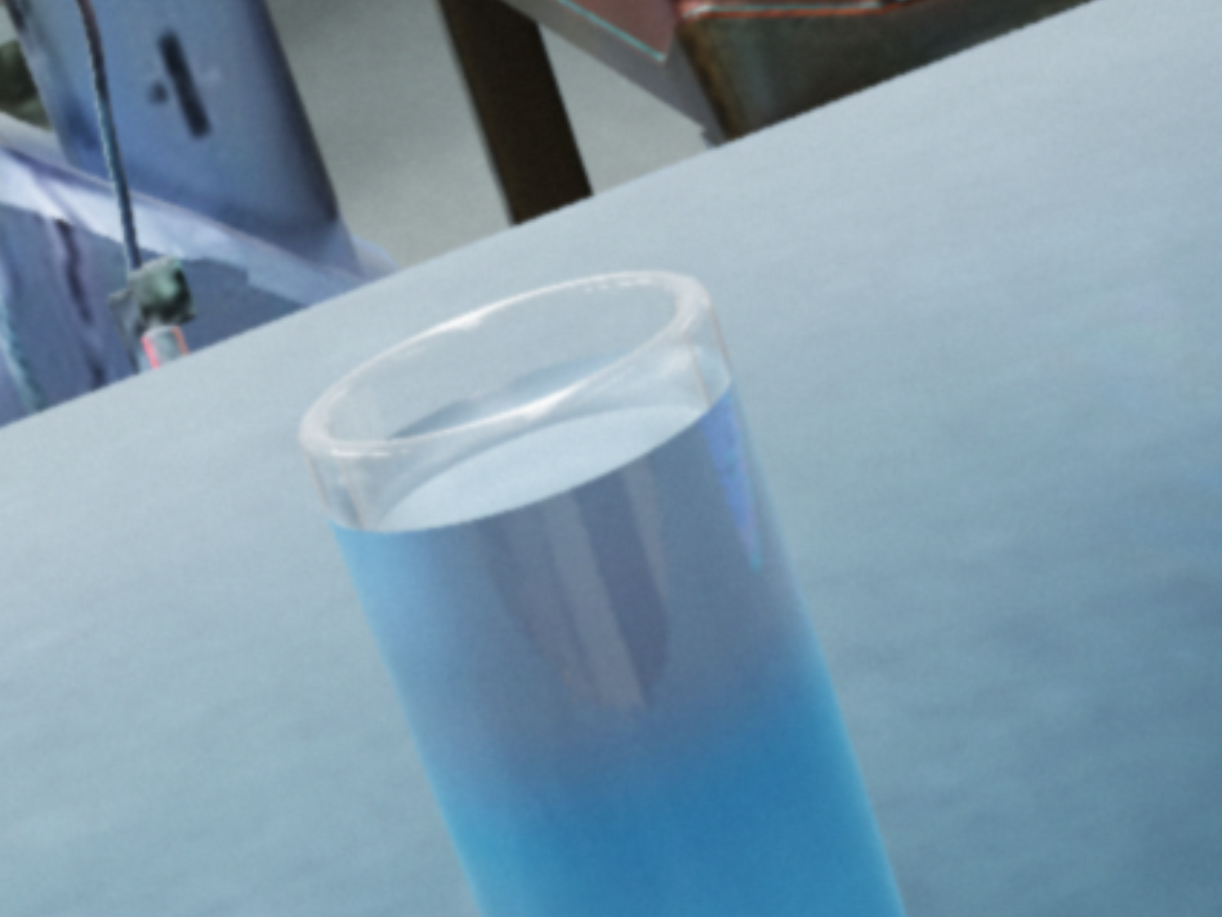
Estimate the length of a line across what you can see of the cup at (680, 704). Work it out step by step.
Actual size ~ 5.3 cm
Edge pixels: (432, 787), (824, 656)
Size in the image = sqrt((824 - 432)**2 + (787 - 656)**2) = 413 px
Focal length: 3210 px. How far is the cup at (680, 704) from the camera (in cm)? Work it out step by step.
Depth = focal length * actual size / size in the image = 3210 * 5.3 / 413 = 41.2 cm
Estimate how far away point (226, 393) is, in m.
0.864
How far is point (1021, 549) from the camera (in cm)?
56.9
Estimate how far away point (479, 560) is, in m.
0.387
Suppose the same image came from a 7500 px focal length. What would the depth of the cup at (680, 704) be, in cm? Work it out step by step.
Depth = focal length * actual size / size in the image = 7500 * 5.3 / 413 = 96.2 cm
